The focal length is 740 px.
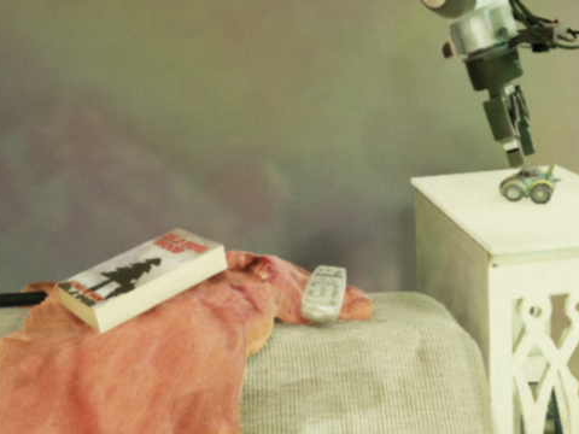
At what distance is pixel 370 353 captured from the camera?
81.9 centimetres

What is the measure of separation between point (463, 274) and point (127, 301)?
0.476 metres

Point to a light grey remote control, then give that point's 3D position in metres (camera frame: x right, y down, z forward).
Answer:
(328, 291), at (0.047, 0.088, 0.887)

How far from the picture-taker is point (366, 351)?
2.691ft

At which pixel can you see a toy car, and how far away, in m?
(515, 187), 1.083 m

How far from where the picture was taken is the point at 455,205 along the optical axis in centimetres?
110.1

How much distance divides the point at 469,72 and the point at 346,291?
0.387m

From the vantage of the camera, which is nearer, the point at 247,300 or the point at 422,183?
the point at 247,300

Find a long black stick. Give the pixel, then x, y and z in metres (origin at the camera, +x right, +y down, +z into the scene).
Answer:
(35,300), at (-0.334, 0.110, 0.974)

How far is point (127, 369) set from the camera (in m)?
0.780

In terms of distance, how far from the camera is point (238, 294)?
2.777ft

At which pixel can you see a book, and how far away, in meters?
(89,294), 0.823 meters

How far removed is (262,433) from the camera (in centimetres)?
78.0

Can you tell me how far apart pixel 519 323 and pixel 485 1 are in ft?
2.118

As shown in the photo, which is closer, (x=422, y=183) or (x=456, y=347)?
(x=456, y=347)

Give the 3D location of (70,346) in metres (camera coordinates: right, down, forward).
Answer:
(-0.233, 0.138, 0.790)

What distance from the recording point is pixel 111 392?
0.769 m

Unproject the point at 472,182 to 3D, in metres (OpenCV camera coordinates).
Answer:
(0.303, -0.057, 1.236)

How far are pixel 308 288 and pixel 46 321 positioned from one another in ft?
1.028

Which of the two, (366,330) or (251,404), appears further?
(366,330)

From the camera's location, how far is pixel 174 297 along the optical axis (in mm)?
872
